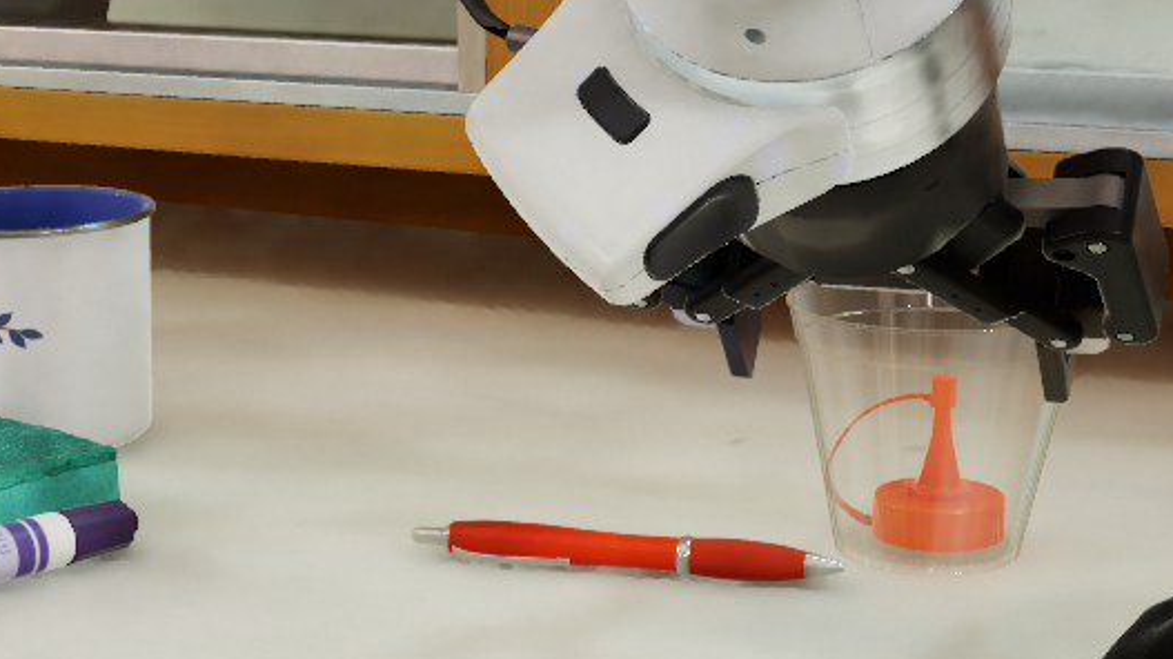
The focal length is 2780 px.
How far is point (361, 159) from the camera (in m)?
1.186
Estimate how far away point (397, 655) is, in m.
0.806
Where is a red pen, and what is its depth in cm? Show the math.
Location: (597, 551)
Endpoints: (412, 535), (845, 568)
Size in the image = sqrt((845 - 412)^2 + (568 - 535)^2) = 434 px
True size: about 13.7 cm
Depth = focal length * true size / size in the image = 2780 * 13.7 / 434 = 87.8 cm
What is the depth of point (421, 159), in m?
1.168
